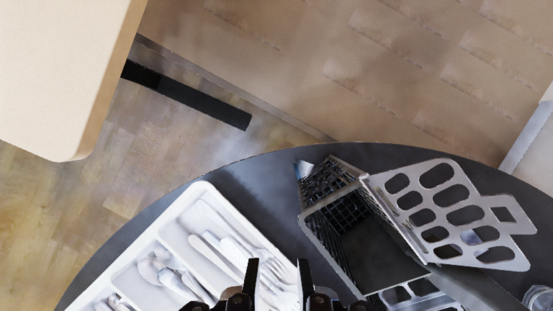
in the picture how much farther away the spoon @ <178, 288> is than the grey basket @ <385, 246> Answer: Close to 0.086 m.
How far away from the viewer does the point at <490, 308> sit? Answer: Looks like 0.148 m.
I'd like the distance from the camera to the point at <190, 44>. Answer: 1.024 m, roughly.
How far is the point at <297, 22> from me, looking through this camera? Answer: The point at <297, 22> sits about 1.010 m away.
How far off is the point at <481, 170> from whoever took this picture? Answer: 0.336 m.
